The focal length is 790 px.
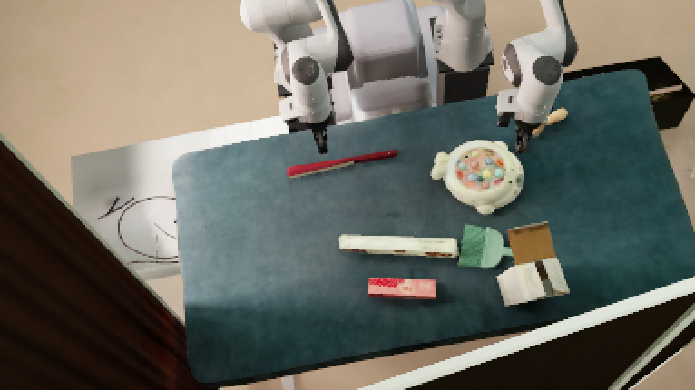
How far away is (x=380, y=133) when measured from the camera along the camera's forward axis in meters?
2.405

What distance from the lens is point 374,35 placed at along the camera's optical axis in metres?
2.526

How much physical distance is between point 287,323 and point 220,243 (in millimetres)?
319

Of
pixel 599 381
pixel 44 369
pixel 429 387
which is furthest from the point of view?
pixel 599 381

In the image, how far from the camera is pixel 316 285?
2.210 meters

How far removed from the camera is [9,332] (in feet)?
4.388

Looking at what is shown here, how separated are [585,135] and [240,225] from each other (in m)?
1.040

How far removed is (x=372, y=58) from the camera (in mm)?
2513

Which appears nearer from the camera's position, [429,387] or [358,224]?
[429,387]

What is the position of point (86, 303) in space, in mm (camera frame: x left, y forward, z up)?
(550, 1655, -229)

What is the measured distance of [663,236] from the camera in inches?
85.89

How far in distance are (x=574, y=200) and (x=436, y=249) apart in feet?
1.391

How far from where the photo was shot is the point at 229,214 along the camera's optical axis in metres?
2.332

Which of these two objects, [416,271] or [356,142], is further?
[356,142]

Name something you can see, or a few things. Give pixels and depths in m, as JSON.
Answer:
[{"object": "long pink box", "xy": [376, 287], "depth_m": 2.158}, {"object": "small green brush", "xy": [481, 245], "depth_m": 2.208}, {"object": "open cardboard box", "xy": [530, 243], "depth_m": 2.043}]

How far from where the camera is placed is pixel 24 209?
1.420m

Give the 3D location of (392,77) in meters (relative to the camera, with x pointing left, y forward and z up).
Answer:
(-0.147, 2.615, 0.380)

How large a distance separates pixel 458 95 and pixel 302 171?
59.8 cm
